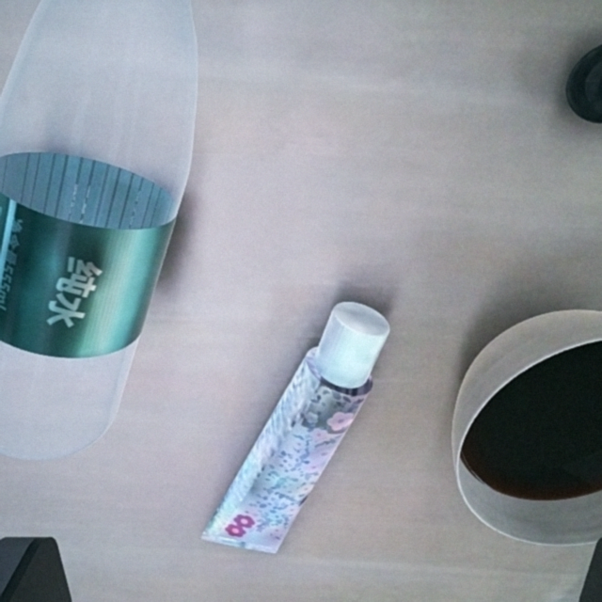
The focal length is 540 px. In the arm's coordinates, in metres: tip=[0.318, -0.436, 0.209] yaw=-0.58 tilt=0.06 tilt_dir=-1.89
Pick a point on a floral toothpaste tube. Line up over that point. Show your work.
Floral toothpaste tube: pixel (309, 446)
Going straight down, the gripper lands at: (304, 221)
Gap right in the picture ≈ 0.003 m
Gap up in the picture ≈ -0.102 m
Picture right, in the arm's axes = (cos(yaw), sin(yaw)) = (cos(-0.58), sin(-0.58)) = (0.836, -0.548)
Picture up, in the arm's axes = (-sin(yaw), cos(yaw)) = (0.548, 0.836)
Move = gap right · picture right + gap up · picture up = 0.003 · (0.836, -0.548) + (-0.102) · (0.548, 0.836) = (-0.053, -0.087) m
New position = tip + move = (0.318, -0.436) + (-0.053, -0.087) = (0.265, -0.523) m
Length of the move = √((-0.053)² + (-0.087)²) = 0.102 m
Lined up before moving (within 0.02 m)? 0.102 ≥ 0.02, so no
